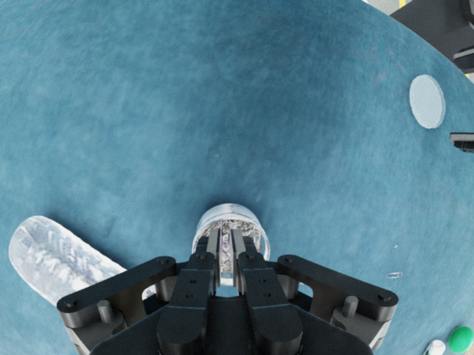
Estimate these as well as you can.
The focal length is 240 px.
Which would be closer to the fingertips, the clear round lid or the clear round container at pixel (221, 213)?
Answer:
clear round container
